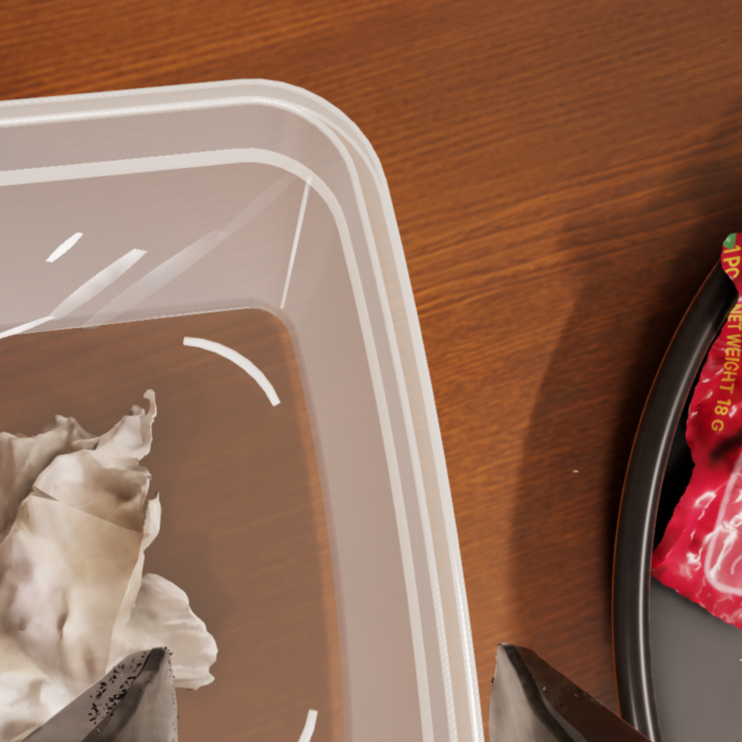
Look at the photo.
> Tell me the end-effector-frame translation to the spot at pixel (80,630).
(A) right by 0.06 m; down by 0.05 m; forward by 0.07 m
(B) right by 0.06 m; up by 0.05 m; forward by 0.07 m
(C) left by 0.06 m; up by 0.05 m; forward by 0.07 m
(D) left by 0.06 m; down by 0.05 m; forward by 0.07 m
(D)
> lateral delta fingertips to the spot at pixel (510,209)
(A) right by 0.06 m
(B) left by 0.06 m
(A)
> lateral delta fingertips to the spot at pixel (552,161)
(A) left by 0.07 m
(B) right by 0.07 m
(B)
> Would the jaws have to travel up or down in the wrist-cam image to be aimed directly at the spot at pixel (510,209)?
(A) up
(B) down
(A)
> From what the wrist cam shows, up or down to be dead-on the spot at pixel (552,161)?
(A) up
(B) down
(A)
